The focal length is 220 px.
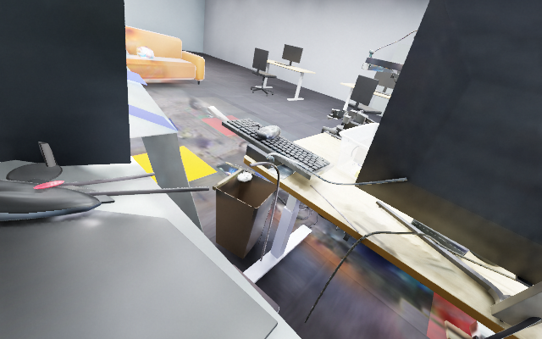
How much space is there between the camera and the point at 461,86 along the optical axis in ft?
1.111

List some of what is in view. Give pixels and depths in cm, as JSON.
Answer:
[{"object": "mouse", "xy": [262, 133], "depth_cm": 75.0}]

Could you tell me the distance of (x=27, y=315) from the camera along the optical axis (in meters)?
0.275

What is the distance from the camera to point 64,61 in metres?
0.386

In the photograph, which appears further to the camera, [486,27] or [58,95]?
[58,95]

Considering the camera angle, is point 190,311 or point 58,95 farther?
point 58,95

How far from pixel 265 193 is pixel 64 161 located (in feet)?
3.151

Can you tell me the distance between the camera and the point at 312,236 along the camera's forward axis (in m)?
1.598

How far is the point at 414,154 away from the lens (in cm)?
43.2

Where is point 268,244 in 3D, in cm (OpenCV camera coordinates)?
(-1.4, 50.5, 145.6)

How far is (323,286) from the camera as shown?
1.274 meters

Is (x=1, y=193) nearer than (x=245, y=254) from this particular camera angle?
Yes

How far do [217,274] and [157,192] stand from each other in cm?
26.4

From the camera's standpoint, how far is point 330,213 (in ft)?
1.919

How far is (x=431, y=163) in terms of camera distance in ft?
1.351

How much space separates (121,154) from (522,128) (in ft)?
2.448

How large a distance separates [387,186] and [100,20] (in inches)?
25.13

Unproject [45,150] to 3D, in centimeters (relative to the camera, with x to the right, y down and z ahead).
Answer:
(-51.8, -4.4, 49.6)
